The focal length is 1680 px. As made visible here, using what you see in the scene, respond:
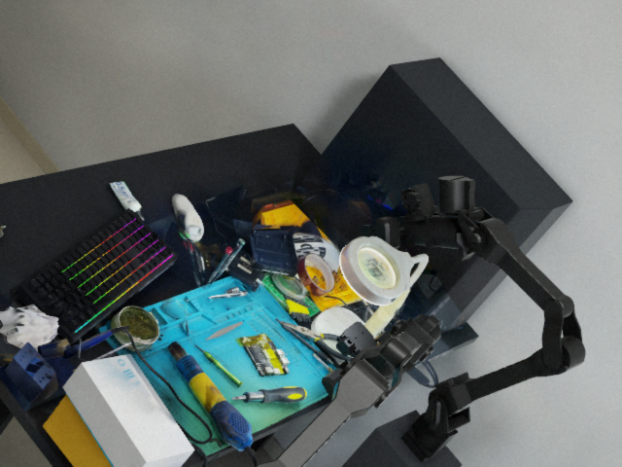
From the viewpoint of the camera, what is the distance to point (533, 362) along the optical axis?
2.986 meters

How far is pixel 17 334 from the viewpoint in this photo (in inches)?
108.97

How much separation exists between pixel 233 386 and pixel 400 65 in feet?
2.582

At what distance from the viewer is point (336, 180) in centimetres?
348.0

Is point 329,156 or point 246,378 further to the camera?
point 329,156

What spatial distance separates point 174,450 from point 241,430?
0.339 metres

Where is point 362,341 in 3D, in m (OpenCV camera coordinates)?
(0.095, 0.196, 3.077)

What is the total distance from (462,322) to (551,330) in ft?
2.031

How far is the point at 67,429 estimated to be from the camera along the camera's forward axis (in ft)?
8.597

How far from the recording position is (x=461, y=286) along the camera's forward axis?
3375 millimetres

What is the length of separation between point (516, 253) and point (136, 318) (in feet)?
2.240

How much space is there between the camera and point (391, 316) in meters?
3.263

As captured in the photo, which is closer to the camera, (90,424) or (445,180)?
(90,424)

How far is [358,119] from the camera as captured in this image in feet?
11.233

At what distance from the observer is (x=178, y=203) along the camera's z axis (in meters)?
3.278

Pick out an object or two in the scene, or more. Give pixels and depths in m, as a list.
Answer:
- dark blue soldering iron stand [24, 370]: 2.640 m
- black keyboard [121, 265]: 3.009 m
- white crumpled tissue [34, 332]: 2.774 m
- white carton [128, 413]: 2.539 m
- circuit board [272, 362]: 3.106 m
- white magnifier lamp [377, 275]: 2.955 m

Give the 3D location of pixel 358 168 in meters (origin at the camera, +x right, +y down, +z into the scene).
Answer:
(0.096, -0.132, 3.444)

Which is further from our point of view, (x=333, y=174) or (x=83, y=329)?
(x=333, y=174)
